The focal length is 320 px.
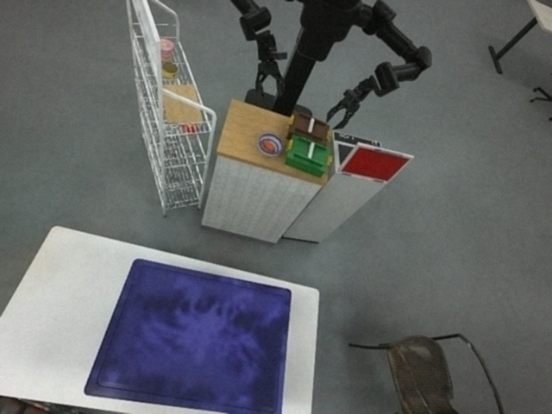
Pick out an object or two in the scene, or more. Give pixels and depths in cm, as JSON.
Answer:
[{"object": "chair", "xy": [435, 392], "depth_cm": 181.5}, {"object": "white wire rack", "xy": [141, 17], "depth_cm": 130.2}, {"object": "counter", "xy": [243, 180], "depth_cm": 166.7}, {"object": "green tub", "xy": [310, 162], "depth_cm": 153.2}, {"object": "bowl", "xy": [269, 136], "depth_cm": 155.9}, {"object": "purple tote", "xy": [241, 325], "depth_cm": 99.9}]

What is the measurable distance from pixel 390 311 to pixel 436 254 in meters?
0.777

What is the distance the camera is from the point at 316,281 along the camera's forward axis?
2.333 metres

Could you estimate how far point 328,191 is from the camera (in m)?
1.796

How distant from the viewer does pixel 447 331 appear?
2.466m

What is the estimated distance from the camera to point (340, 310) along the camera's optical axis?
2282mm

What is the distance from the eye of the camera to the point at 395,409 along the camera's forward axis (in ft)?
6.830

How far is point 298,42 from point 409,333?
2.122 metres

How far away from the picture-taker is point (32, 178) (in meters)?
2.069

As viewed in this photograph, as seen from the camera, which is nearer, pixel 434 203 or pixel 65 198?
pixel 65 198

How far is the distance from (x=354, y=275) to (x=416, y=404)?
907 mm

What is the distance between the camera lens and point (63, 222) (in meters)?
2.000

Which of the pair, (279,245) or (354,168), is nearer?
(354,168)

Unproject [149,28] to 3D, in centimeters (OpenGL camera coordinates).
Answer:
(-47.4, 66.7, -119.2)

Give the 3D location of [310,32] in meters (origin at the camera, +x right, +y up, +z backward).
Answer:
(0.175, 0.898, -1.637)

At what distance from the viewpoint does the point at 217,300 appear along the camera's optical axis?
1006 millimetres

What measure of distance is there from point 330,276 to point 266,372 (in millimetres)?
1492

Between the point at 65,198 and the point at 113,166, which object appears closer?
the point at 65,198
